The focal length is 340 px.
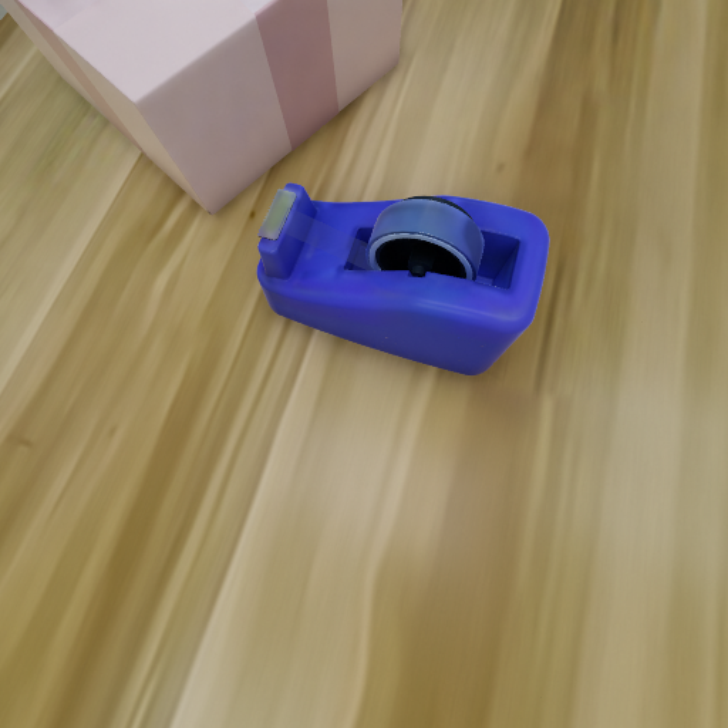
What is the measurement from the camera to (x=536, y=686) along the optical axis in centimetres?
12.9

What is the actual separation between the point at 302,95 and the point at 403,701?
0.279 meters

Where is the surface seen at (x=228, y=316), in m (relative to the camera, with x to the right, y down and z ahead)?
(-0.070, -0.024, 0.174)

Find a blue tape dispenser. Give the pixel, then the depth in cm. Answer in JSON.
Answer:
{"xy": [464, 323], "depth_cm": 11.8}

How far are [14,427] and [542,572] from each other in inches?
9.78

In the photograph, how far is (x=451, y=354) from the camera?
143 mm

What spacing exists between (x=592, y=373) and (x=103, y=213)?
27.5 cm

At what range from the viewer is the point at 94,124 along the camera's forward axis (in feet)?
0.697

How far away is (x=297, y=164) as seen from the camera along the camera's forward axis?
0.198 metres

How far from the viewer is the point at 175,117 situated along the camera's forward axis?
14.2 cm

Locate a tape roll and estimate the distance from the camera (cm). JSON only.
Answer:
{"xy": [434, 226], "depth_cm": 10.6}

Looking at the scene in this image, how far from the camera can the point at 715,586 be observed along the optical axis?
0.135m

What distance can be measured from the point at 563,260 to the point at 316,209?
0.128 m

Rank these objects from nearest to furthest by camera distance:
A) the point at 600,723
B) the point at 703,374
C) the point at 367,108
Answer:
the point at 600,723
the point at 703,374
the point at 367,108

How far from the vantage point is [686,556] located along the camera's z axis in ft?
0.453

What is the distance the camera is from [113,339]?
0.569ft

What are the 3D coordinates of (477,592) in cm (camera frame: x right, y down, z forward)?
(4.6, 9.3, 13.8)

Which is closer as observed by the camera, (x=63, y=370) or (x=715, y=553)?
(x=715, y=553)

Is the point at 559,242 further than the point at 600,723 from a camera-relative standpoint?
Yes
